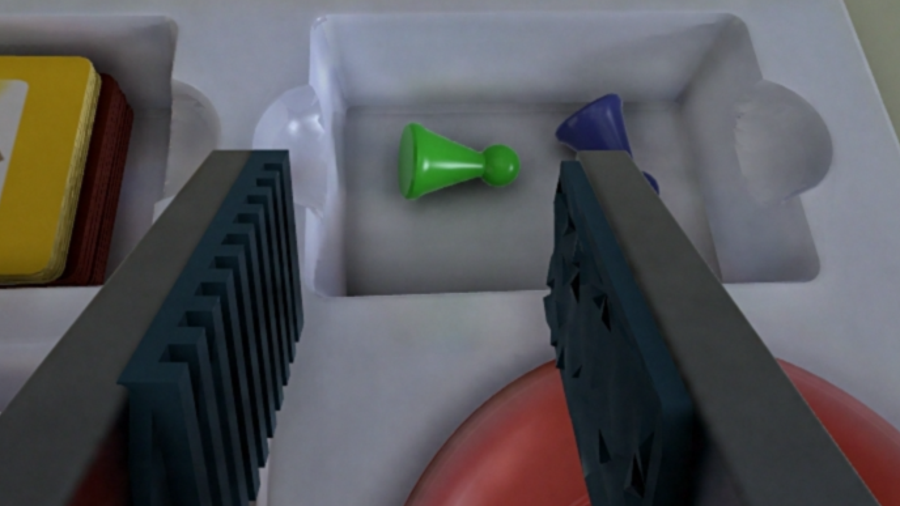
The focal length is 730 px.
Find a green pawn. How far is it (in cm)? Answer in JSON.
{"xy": [428, 160], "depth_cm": 15.3}
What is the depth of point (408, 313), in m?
0.126
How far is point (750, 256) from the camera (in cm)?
15.3
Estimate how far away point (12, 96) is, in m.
0.147
